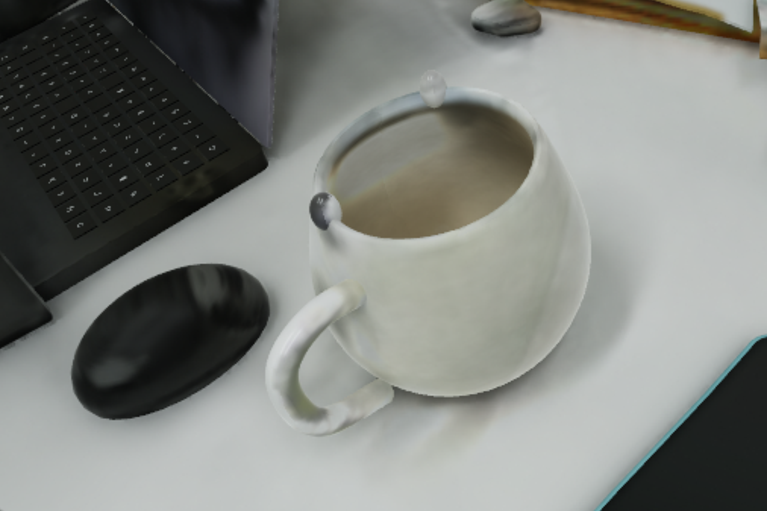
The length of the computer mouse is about 0.099 m.
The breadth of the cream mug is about 0.109 m.
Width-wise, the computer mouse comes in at 0.058 m.
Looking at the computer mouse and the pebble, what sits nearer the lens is the computer mouse.
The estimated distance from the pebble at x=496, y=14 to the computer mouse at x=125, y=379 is 0.333 m.
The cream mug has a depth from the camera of 0.263 m.
